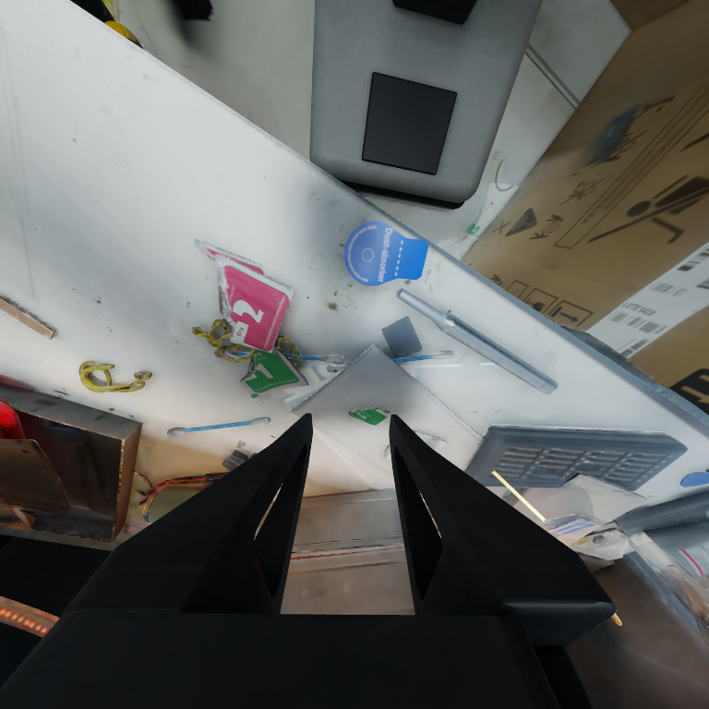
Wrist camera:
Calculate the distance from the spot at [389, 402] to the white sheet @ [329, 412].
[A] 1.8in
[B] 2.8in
[A]
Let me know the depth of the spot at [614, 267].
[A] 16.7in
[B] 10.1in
[A]
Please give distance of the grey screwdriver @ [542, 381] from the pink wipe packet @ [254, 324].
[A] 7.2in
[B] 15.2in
[A]
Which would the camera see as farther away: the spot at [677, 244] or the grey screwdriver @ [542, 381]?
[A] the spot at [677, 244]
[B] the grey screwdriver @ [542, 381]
[A]
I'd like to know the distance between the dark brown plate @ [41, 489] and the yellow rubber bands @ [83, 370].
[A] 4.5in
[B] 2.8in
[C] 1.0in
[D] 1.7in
[A]
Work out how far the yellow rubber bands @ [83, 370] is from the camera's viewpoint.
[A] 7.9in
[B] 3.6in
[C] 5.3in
[C]
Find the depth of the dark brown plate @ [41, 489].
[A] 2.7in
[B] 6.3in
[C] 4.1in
[B]
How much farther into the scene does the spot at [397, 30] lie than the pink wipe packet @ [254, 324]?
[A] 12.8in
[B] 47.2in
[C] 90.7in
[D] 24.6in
[A]
